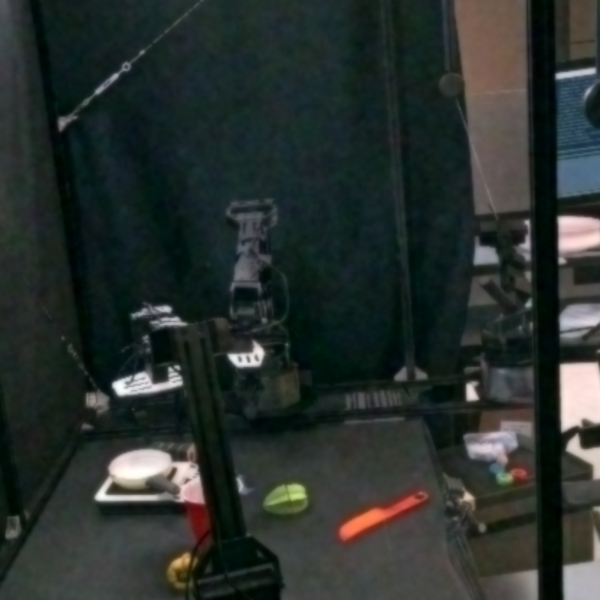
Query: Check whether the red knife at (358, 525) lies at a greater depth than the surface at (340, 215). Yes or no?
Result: no
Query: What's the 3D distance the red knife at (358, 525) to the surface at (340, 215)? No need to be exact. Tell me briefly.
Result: Around 0.8 m.
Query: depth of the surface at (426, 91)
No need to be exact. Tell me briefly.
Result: About 2.0 m from the camera.
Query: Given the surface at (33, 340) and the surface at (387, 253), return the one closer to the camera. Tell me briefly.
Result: Closer: the surface at (33, 340)
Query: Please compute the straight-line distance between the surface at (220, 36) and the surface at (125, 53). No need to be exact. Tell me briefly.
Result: roughly 0.2 m
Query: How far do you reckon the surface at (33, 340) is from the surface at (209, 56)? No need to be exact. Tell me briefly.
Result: Roughly 0.7 m in a straight line.
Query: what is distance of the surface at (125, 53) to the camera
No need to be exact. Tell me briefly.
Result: 1.9 m, roughly.
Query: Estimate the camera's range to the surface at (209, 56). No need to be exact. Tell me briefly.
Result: Close to 1.9 m.
